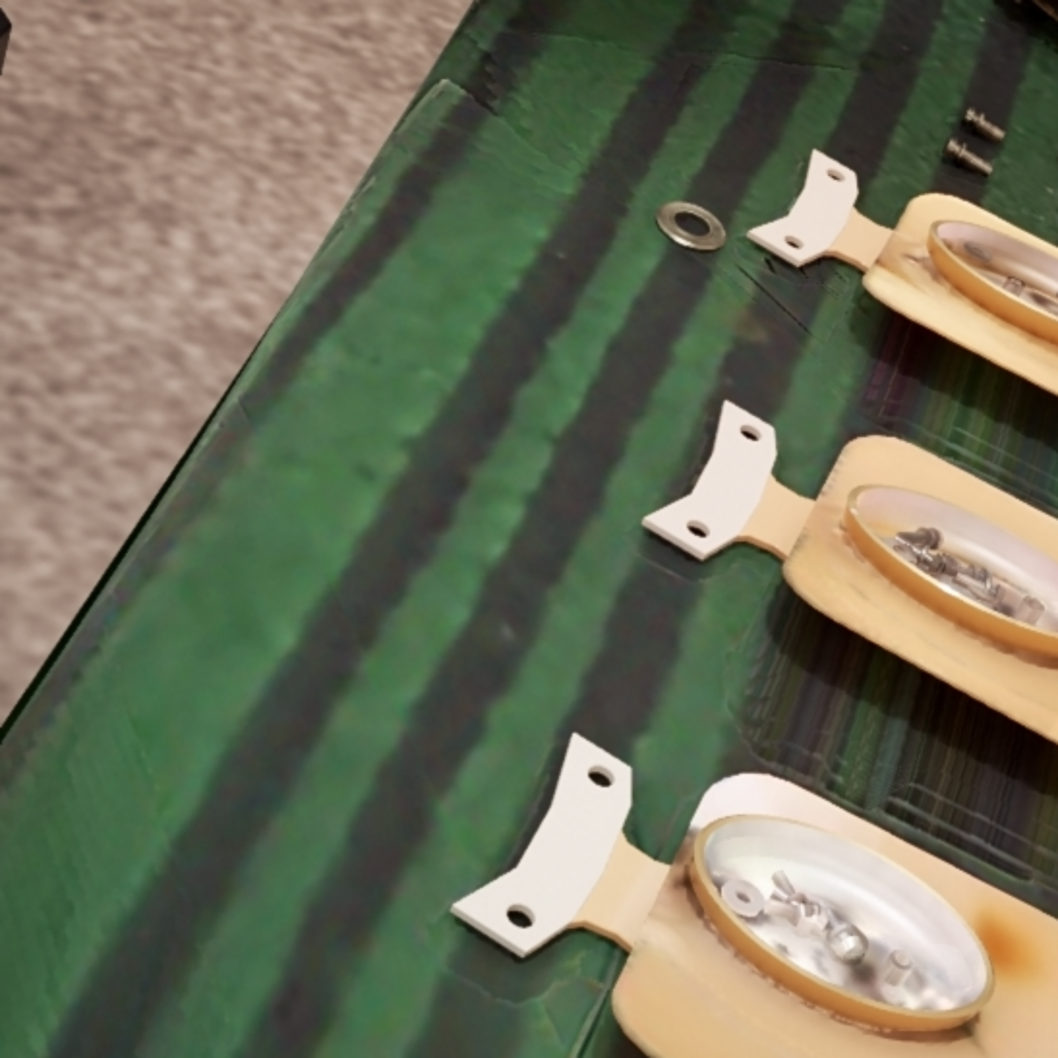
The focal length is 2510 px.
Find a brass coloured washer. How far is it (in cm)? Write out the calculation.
Pixel: (703, 217)
Opposite edges: (657, 210), (722, 243)
Apparent span = sqrt((722 - 657)^2 + (243 - 210)^2) = 73 px
Real span ≈ 2.5 cm
Depth = focal length * real span / apparent span = 2510 * 2.5 / 73 = 86.0 cm
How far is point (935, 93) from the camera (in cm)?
98.7
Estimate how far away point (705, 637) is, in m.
0.698
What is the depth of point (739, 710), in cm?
68.2
